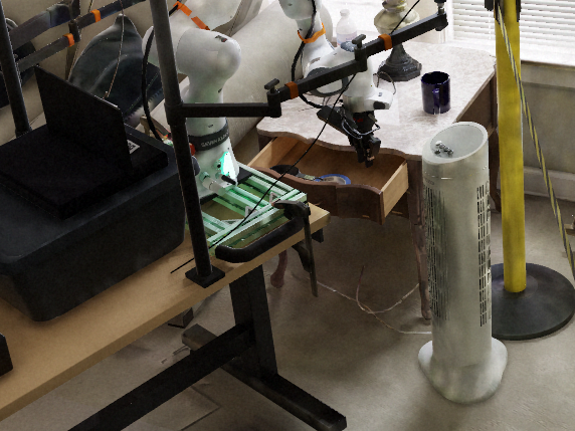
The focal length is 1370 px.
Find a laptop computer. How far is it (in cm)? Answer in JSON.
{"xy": [94, 171], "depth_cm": 302.0}
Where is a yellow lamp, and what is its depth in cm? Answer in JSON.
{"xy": [389, 4], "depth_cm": 399.4}
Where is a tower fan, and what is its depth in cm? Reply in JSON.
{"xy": [465, 278], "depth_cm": 353.4}
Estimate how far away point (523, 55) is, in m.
4.220
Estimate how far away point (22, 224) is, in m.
2.954
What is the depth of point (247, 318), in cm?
359.6
